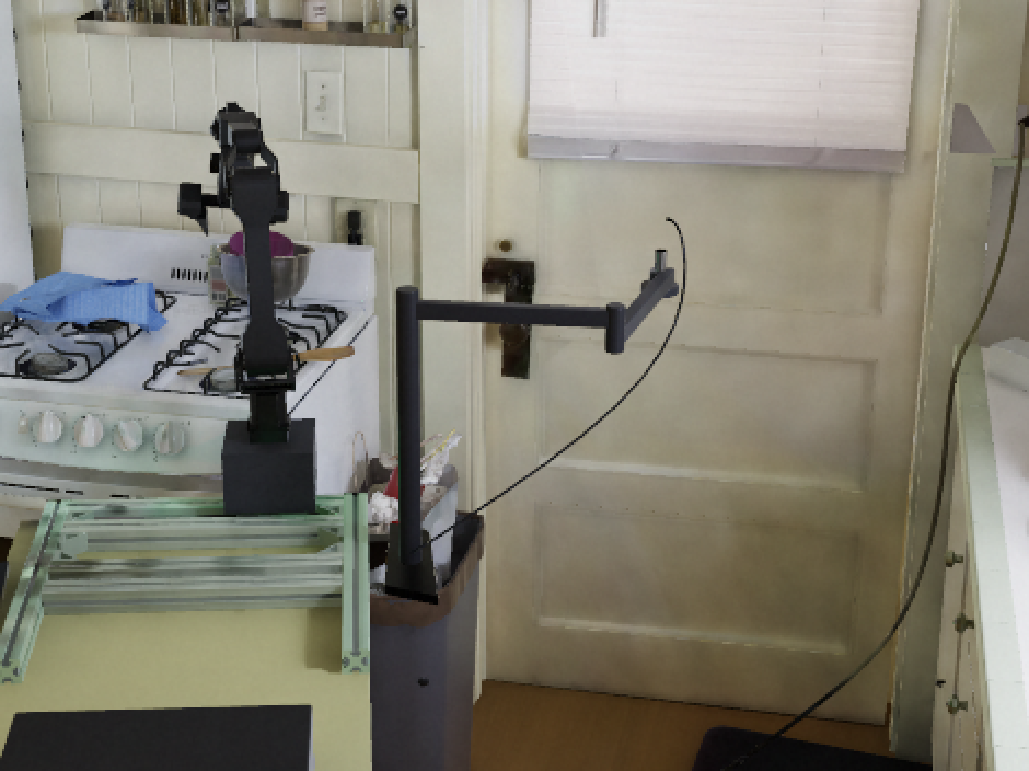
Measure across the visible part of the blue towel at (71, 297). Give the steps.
Physical span: about 26.6 cm
Endpoints: (18, 291), (157, 308)
Span in pixels = sqrt((157 - 18)^2 + (308 - 291)^2) = 140 px
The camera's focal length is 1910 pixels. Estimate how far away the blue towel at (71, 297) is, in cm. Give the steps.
Distance from the camera = focal length * physical span / span in pixels = 1910 * 26.6 / 140 = 362.9 cm
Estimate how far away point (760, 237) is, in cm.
359.8
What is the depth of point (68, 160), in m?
3.665
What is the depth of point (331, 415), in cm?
337.3
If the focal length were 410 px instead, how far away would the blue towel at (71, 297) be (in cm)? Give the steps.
Distance from the camera = focal length * physical span / span in pixels = 410 * 26.6 / 140 = 77.9 cm
